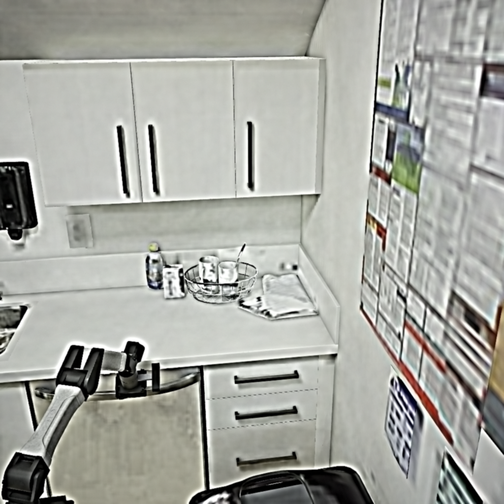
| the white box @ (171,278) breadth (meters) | 0.09 |
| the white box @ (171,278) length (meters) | 0.14 |
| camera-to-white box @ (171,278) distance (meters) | 2.26 |
